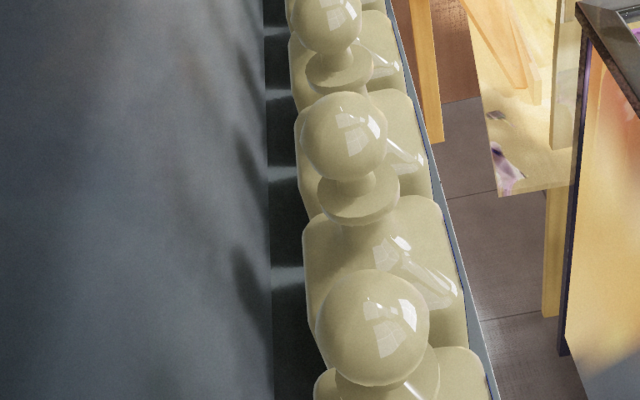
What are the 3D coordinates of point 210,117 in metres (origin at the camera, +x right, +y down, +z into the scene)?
(-0.061, -0.046, 0.372)

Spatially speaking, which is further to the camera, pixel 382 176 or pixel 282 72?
pixel 282 72

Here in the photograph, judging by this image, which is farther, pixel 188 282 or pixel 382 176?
pixel 382 176

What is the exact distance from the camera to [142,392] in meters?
0.213

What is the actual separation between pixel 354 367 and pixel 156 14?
19.2 centimetres

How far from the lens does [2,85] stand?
0.552ft

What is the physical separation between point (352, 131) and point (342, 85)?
9.8 centimetres

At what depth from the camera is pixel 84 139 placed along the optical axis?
8.21 inches

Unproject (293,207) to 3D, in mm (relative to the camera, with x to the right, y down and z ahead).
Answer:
(-19, 6, 484)

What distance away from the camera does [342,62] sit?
1.186 feet

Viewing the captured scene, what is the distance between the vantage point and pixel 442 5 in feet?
6.189

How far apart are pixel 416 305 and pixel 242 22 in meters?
0.383

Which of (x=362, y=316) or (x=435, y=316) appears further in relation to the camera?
(x=435, y=316)

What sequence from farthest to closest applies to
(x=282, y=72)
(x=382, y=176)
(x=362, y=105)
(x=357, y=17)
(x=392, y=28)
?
(x=282, y=72) → (x=392, y=28) → (x=357, y=17) → (x=382, y=176) → (x=362, y=105)

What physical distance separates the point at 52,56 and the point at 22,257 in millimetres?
68

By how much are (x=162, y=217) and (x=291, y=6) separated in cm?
30.3

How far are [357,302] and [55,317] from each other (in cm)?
8.7

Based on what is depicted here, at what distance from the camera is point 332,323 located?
208 mm

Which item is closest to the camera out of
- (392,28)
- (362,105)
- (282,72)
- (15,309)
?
(15,309)

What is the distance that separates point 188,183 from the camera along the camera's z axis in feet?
1.008

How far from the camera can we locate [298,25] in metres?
0.340

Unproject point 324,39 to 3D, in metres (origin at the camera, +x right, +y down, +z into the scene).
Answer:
(0.002, -0.081, 0.339)

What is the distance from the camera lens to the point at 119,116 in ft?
0.790
